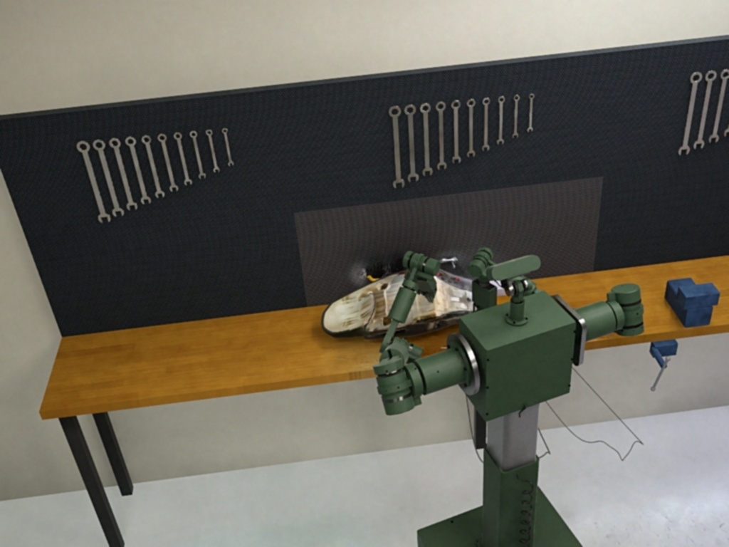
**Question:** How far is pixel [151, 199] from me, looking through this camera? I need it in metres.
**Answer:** 3.05 meters

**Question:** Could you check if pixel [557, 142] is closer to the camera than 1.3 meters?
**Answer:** no

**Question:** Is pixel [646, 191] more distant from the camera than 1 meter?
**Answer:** yes

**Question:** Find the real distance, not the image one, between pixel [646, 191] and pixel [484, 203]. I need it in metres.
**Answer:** 0.65 meters

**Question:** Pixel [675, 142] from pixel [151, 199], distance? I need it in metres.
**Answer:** 1.98 meters

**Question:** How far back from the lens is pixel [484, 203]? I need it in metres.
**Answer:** 3.21 meters

